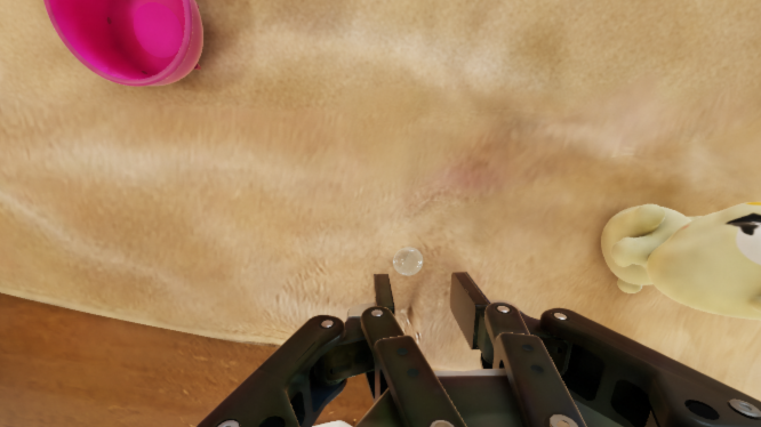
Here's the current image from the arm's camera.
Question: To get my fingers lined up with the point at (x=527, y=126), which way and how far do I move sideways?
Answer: Right: 6.9 cm

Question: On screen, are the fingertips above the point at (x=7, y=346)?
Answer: Yes

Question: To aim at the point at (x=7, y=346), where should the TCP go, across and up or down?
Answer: Left: 28.2 cm, down: 6.6 cm

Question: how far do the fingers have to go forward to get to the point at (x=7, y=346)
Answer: Approx. 5.2 cm

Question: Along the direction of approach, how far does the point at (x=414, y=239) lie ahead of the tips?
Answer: Approx. 4.8 cm

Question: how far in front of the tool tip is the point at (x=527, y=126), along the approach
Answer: Approx. 5.2 cm

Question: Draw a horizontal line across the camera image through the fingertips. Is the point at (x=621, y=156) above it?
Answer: Yes

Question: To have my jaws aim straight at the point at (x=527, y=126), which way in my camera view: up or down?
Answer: Up

